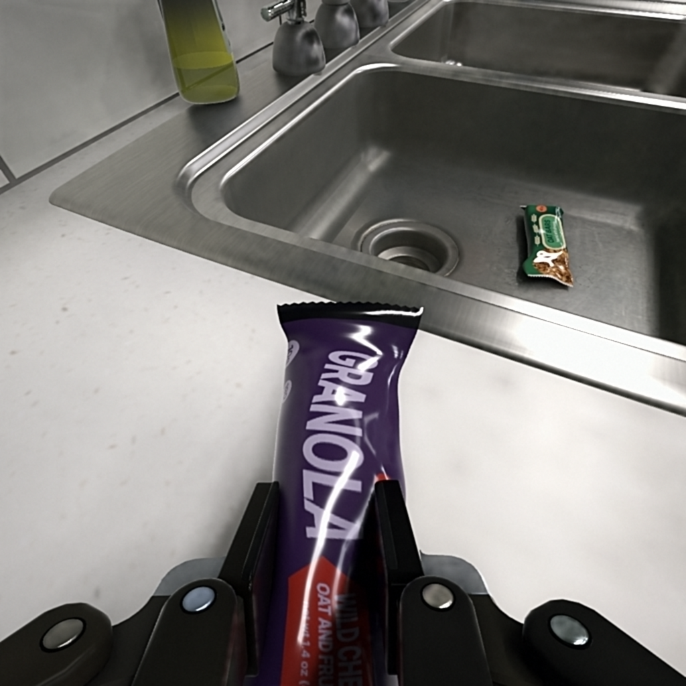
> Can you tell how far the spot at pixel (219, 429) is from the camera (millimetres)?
Its depth is about 179 millimetres.
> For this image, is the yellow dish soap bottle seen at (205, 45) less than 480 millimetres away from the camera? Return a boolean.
true
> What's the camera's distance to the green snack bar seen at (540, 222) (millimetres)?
Somewhere near 451 millimetres.
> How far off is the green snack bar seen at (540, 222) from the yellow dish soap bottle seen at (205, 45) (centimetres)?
I get 38.2 centimetres.
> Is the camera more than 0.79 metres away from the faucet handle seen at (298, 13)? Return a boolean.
false
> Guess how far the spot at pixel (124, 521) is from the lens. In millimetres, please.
Approximately 154 millimetres.
